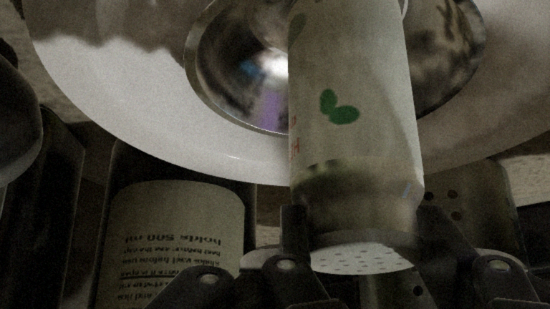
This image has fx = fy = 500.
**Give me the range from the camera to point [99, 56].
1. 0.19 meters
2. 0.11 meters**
1

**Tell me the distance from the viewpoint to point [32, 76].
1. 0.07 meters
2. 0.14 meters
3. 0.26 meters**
3

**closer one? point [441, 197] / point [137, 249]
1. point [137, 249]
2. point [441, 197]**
1

